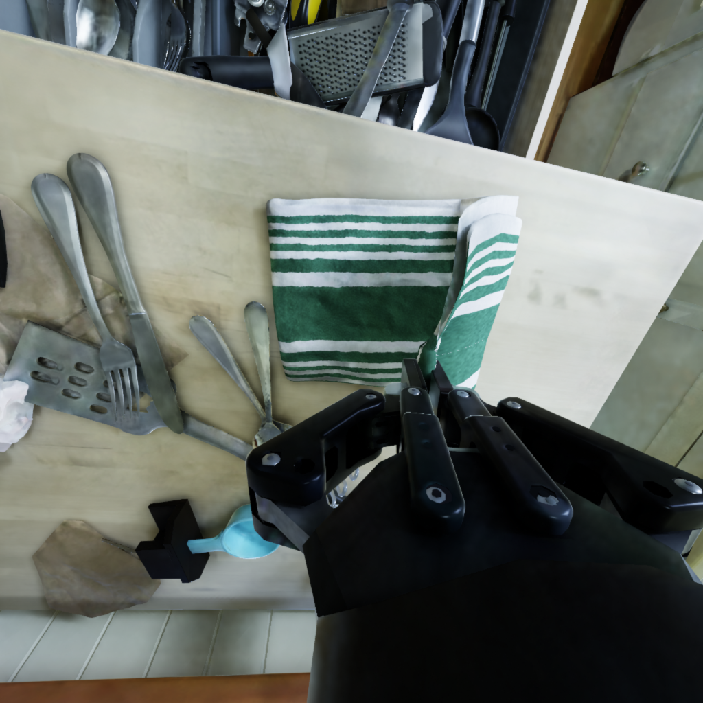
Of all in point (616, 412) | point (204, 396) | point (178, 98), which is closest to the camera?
point (178, 98)

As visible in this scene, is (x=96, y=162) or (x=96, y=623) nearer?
(x=96, y=162)

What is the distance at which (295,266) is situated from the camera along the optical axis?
0.26 meters

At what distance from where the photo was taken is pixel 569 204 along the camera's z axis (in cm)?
26.3

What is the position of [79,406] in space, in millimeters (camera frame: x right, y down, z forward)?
(-265, 54, 291)

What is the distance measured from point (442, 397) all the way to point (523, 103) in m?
0.41

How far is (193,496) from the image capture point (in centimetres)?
36.5

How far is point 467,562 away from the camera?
61mm

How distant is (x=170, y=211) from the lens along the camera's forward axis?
24.0 centimetres

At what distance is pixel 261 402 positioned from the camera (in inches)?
12.56

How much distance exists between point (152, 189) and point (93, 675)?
0.64 metres

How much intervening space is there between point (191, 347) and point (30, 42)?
0.23 m

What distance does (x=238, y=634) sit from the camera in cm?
48.2

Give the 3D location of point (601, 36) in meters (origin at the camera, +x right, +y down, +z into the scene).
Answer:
(0.791, -0.998, 0.941)

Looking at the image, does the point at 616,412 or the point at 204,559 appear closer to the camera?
the point at 204,559

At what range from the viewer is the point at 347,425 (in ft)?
0.34

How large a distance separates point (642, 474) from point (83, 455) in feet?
1.49

